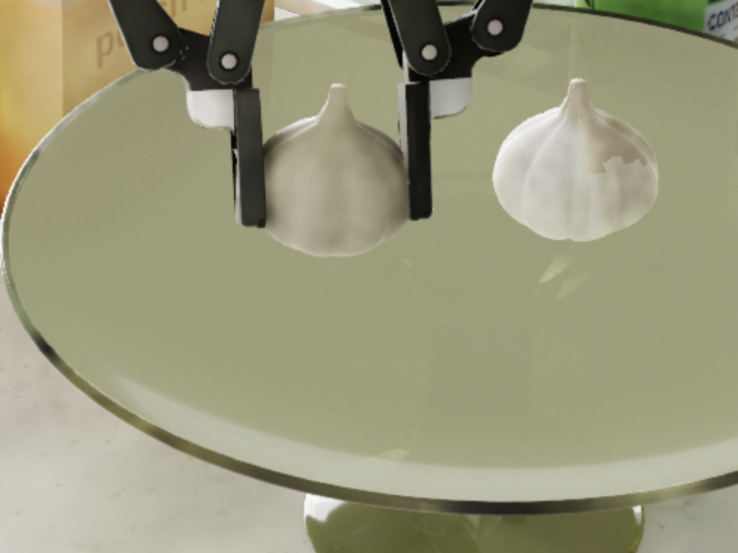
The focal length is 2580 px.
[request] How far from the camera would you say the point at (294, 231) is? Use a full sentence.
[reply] The camera's distance to the point at (294, 231) comes out to 69.8 centimeters.
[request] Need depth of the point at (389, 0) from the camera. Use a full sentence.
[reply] The camera is separated from the point at (389, 0) by 69.7 centimeters.
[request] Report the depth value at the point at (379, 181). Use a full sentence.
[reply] The depth of the point at (379, 181) is 69.5 centimeters.
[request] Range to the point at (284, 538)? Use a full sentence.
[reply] The camera sees the point at (284, 538) at a depth of 86.4 centimeters.
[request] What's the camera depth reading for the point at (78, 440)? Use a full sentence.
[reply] Seen from the camera, the point at (78, 440) lies at a depth of 91.1 centimeters.
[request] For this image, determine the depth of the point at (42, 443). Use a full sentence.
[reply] The camera sees the point at (42, 443) at a depth of 91.0 centimeters.
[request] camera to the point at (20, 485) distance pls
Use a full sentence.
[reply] The range from the camera to the point at (20, 485) is 88.9 centimeters.
